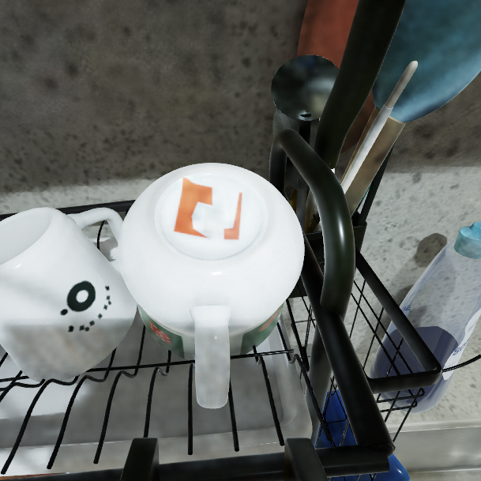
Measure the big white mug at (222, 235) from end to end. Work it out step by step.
Physical size ~ 12.8 cm
Edge pixels: (156, 340), (260, 177)
Size in pixels = sqrt((260 - 156)**2 + (340 - 177)**2) = 193 px
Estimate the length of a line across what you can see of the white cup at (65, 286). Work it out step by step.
Physical size ~ 11.6 cm
Edge pixels: (6, 218), (116, 346)
Size in pixels = sqrt((116 - 6)**2 + (346 - 218)**2) = 169 px
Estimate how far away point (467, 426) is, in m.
0.459
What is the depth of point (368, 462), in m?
0.130
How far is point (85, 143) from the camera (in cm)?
33.3
